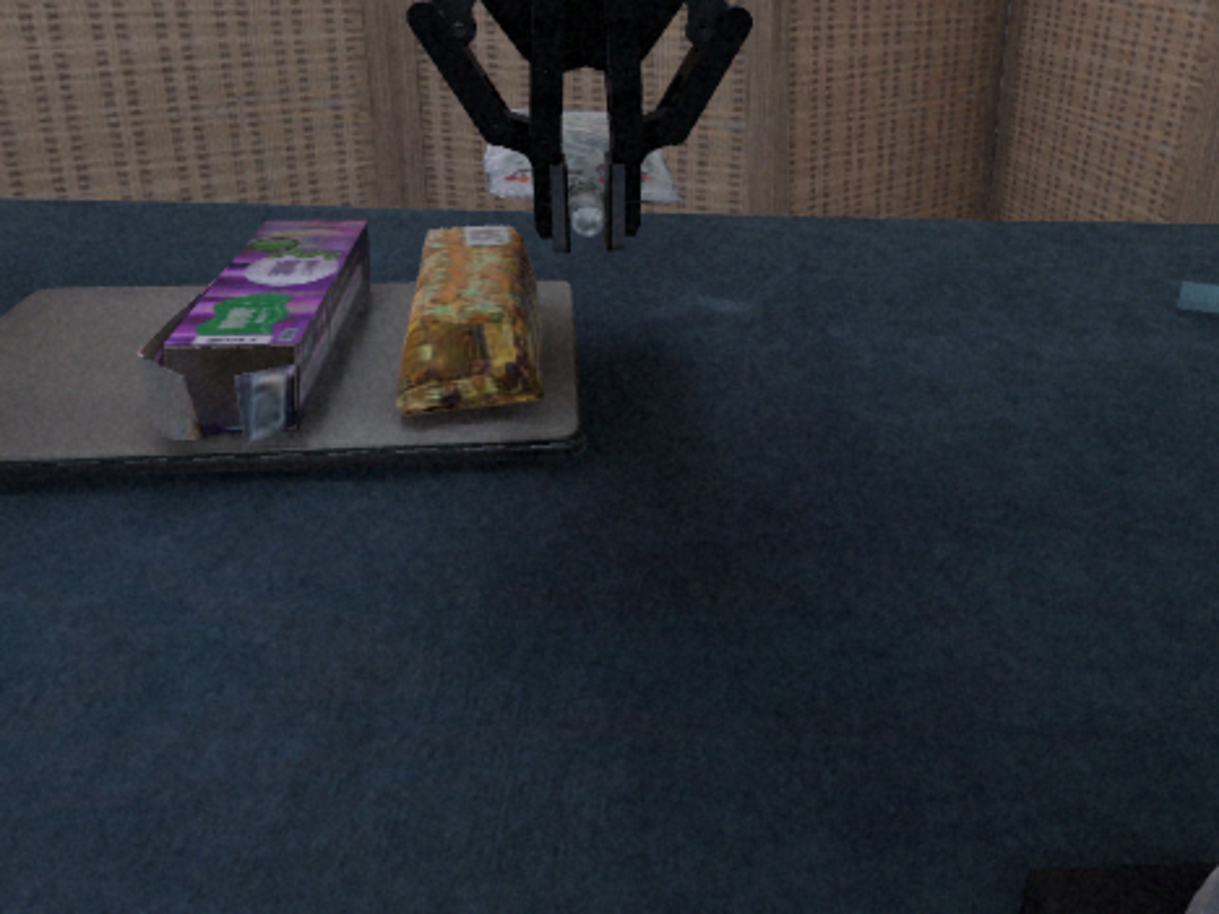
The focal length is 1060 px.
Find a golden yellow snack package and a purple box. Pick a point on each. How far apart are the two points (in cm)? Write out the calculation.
Golden yellow snack package: at (464, 363), depth ≈ 47.9 cm
Purple box: at (321, 272), depth ≈ 52.2 cm
Gap across the image ≈ 9.2 cm
Depth gap = 52.2 − 47.9 = 4.3 cm
Total distance = √(gap across the image² + depth gap²) = √(9.2² + 4.3²) = 10.2 cm
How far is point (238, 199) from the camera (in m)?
1.333
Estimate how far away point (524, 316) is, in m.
0.492
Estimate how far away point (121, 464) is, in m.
0.437
